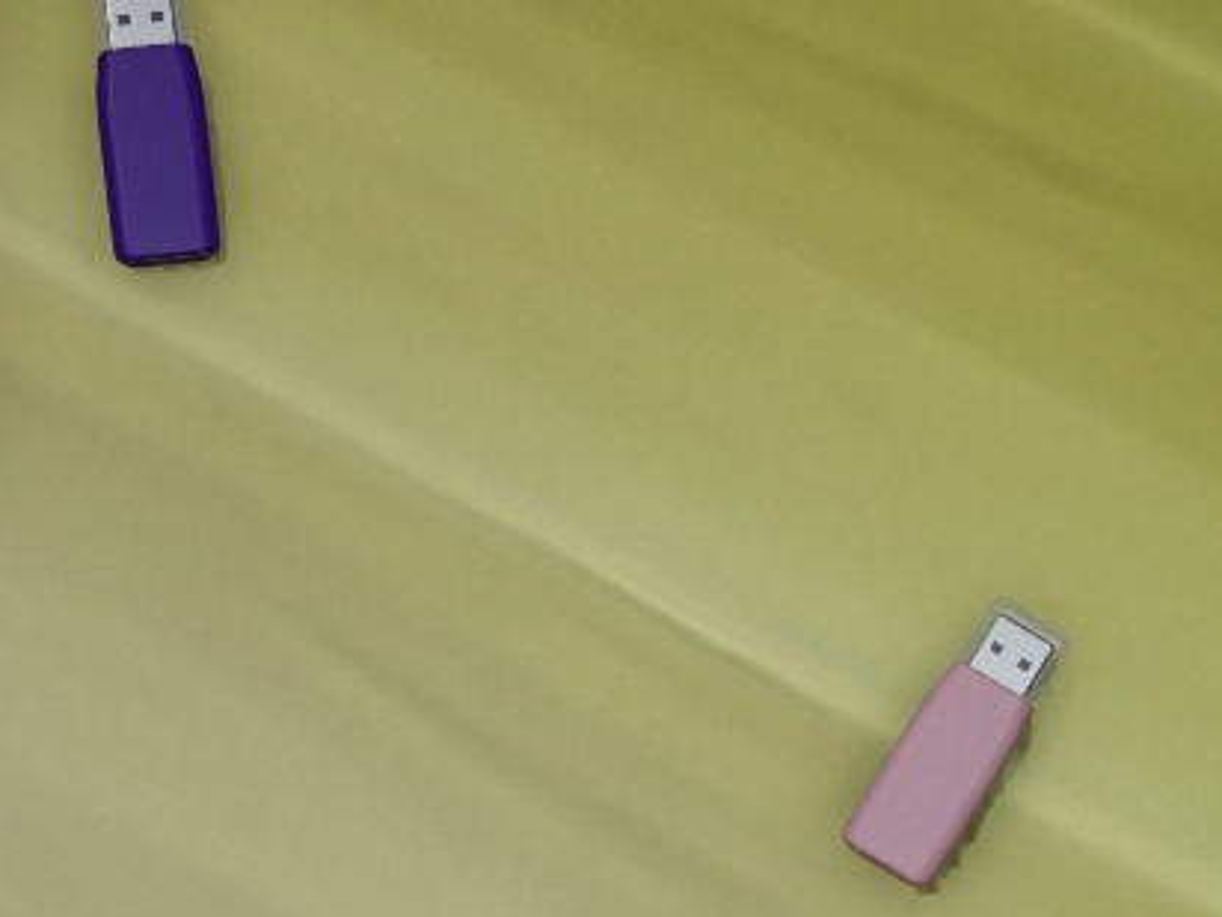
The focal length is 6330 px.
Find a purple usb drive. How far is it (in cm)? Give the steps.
Location: (182, 215)
Edges: (144, 44), (168, 263)
Span in the image = sqrt((168 - 144)**2 + (263 - 44)**2) = 220 px
Actual span ~ 4.1 cm
Distance = focal length * actual span / span in the image = 6330 * 4.1 / 220 = 118.0 cm
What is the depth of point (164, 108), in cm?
116.1
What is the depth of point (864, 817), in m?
1.13
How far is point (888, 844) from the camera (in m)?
1.13
